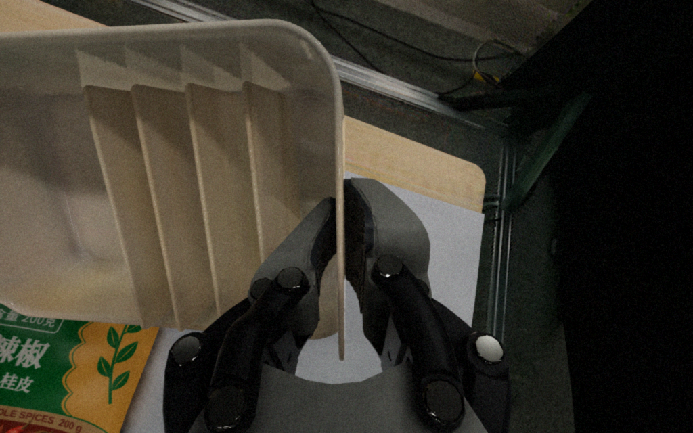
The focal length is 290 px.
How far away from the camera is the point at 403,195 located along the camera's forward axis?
383mm

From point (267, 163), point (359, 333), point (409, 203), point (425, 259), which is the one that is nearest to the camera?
point (425, 259)

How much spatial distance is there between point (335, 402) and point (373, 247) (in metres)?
0.041

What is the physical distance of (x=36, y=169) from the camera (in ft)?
0.647

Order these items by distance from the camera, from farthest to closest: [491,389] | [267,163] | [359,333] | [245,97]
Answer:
[359,333] → [267,163] → [245,97] → [491,389]

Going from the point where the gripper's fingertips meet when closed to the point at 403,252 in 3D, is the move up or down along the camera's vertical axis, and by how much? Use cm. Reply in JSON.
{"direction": "down", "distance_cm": 1.9}

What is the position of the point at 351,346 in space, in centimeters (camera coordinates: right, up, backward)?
(0.6, -14.7, -32.9)

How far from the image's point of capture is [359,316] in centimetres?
33.7

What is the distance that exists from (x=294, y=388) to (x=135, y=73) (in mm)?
151

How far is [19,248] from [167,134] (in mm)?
151

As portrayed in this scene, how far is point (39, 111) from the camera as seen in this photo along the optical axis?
19.5 centimetres

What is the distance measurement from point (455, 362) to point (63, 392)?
0.345 metres

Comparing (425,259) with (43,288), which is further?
(43,288)

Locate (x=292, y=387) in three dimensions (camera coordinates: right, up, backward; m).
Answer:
(-0.012, -0.038, -0.065)

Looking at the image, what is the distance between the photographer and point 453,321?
3.51 inches

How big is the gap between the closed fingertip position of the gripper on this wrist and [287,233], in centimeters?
5.1

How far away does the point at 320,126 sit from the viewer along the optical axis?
0.583 feet

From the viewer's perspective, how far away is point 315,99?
174 mm

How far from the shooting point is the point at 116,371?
26.3 centimetres

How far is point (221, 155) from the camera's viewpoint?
145 millimetres

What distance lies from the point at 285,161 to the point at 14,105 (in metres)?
0.179

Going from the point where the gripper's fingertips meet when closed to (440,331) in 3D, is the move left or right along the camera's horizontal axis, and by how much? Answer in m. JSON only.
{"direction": "right", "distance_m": 0.024}

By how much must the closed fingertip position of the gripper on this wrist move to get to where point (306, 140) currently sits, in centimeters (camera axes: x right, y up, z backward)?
(-2.2, 4.0, -4.9)

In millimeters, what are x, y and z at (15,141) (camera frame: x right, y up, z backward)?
(-212, 48, -186)

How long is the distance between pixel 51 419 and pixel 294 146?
310 millimetres

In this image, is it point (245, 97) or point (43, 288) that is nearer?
point (245, 97)

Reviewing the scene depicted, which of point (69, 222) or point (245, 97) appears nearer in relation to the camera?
point (245, 97)
